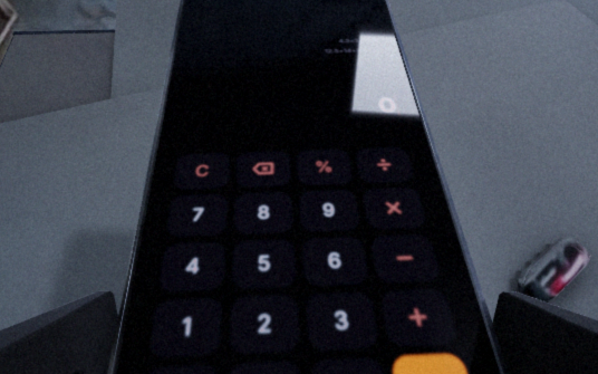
Prompt: In terms of distance from the camera, does point x=154, y=334 exceed point x=111, y=86? (yes/no)
Response: no

Prompt: Give me the range from the camera to point x=539, y=92.
Response: around 43.7 cm

Prompt: How far does point x=309, y=280 lie from the point of view of this shot?
Response: around 8.3 cm

Prompt: Compute the depth of point x=584, y=308 in camera coordinates.
Response: around 30.3 cm

Prompt: What is the distance between the camera and point x=503, y=5?
Response: around 53.3 cm

Prompt: What's the distance between point x=154, y=334 and point x=539, y=92?
Response: around 47.8 cm

Prompt: Checking: how far is point x=363, y=56 from my camera right now?
Response: around 12.5 cm

Prompt: Estimate how far point x=584, y=308 lies from point x=503, y=5 in the physical scene.
Response: around 40.4 cm

